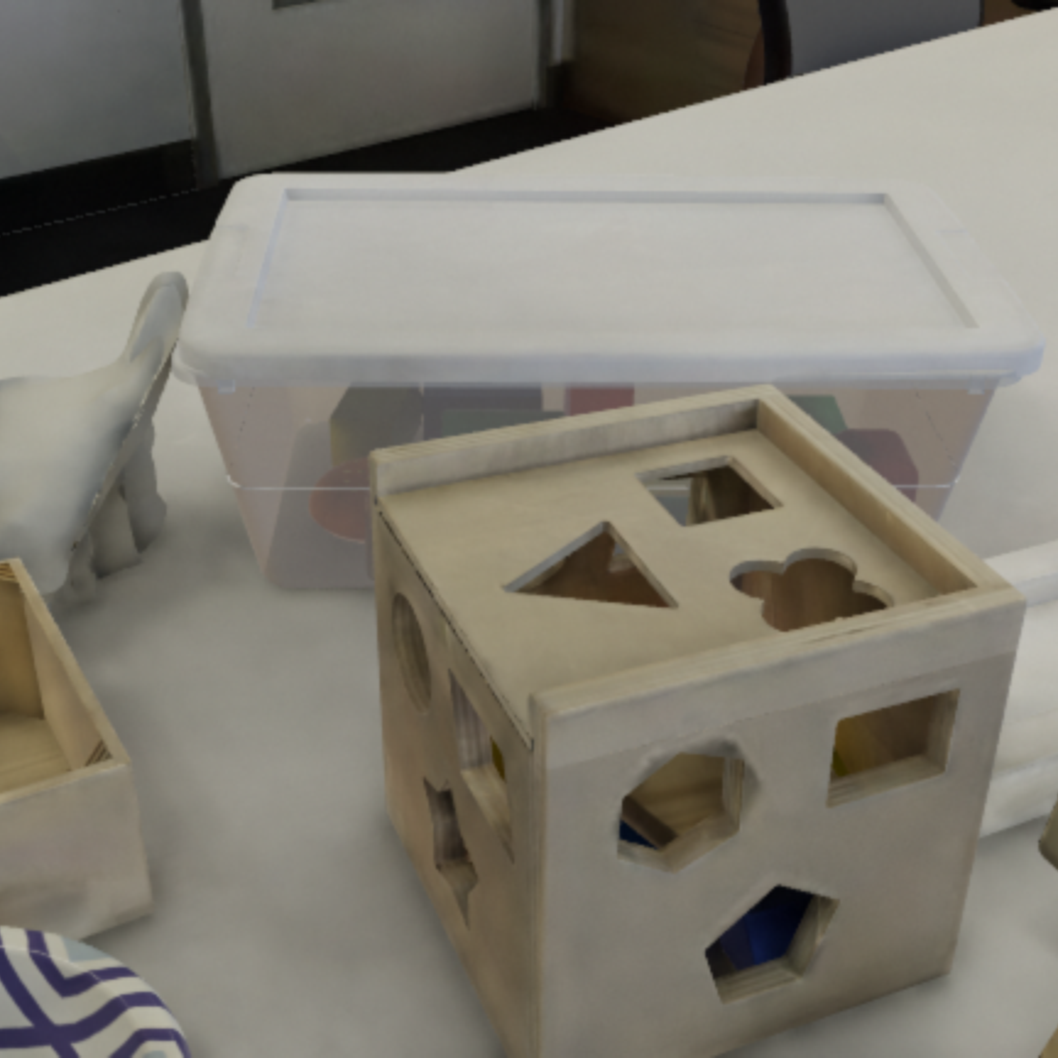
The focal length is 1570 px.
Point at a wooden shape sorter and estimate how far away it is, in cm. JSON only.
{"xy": [811, 608], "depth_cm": 50.7}
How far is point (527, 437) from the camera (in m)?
0.483
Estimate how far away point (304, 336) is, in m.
0.589
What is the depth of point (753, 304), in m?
0.644
